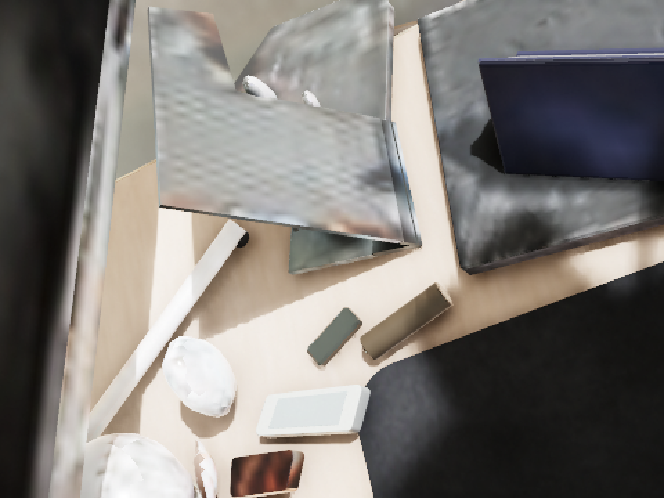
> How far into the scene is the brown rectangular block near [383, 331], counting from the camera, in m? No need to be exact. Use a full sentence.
As far as I can tell, the brown rectangular block near [383, 331] is 0.44 m from the camera.
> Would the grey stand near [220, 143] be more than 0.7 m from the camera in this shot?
no
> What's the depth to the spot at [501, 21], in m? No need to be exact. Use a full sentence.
From the lens, the spot at [501, 21] is about 0.46 m away.
